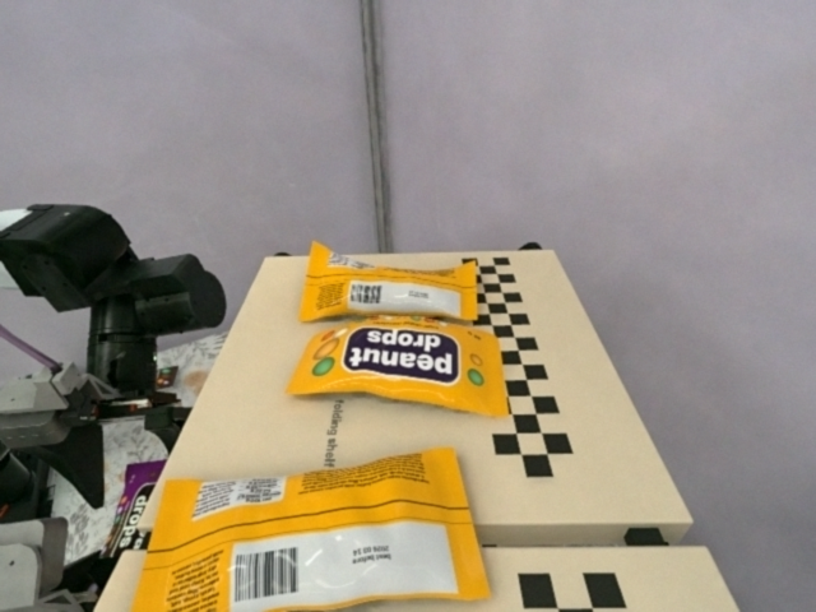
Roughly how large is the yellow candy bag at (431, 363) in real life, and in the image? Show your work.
Physical span ≈ 12.4 cm
Edge pixels: (304, 349), (503, 371)
Apparent span = √((503 − 304)² + (371 − 349)²) = 200 px
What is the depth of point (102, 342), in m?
0.397
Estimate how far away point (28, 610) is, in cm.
24.4
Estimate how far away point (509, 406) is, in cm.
23.9
